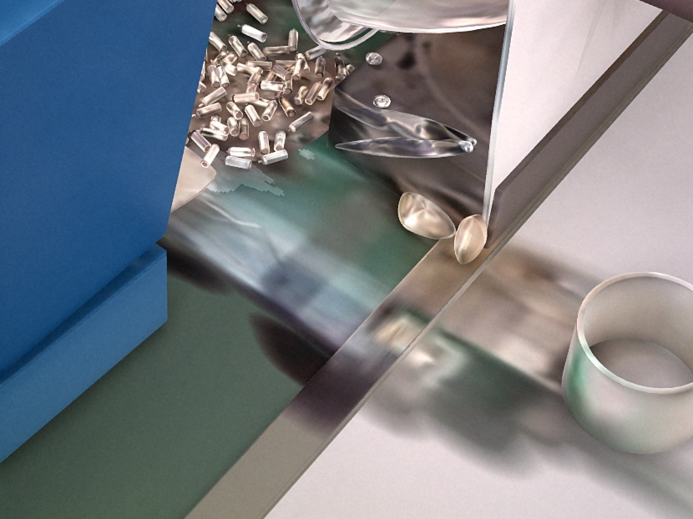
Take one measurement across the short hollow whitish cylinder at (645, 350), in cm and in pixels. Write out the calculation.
True span ≈ 8.8 cm
Endpoints: (611, 447), (673, 276)
Apparent span = √((673 − 611)² + (447 − 276)²) = 182 px
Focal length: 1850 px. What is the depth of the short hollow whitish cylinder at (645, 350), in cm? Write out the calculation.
Distance = focal length × true span / apparent span = 1850 × 8.8 / 182 = 89.5 cm
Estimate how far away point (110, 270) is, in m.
0.835
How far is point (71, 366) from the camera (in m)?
0.846
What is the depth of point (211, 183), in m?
0.967
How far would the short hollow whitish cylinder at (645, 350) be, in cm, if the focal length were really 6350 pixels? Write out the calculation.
Distance = focal length × true span / apparent span = 6350 × 8.8 / 182 = 307.0 cm
